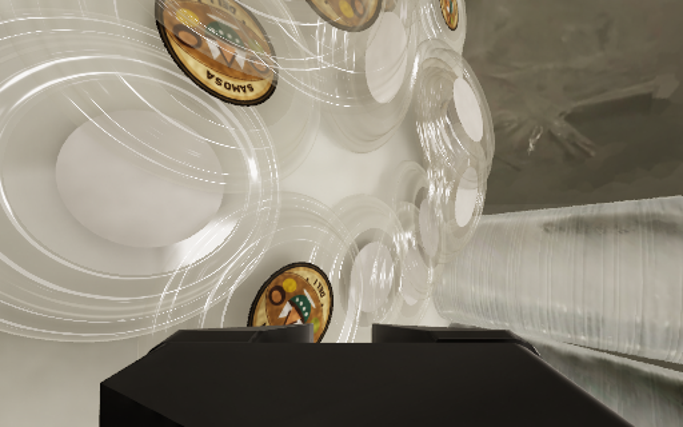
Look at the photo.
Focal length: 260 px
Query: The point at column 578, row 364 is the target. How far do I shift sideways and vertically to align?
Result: 26.0 cm right / 10.8 cm down
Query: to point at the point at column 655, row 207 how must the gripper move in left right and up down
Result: 28.2 cm right / 6.4 cm up
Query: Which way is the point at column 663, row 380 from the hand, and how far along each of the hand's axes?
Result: 31.0 cm right / 10.3 cm down / 13.3 cm forward
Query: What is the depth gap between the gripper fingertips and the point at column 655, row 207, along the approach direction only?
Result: 11.5 cm
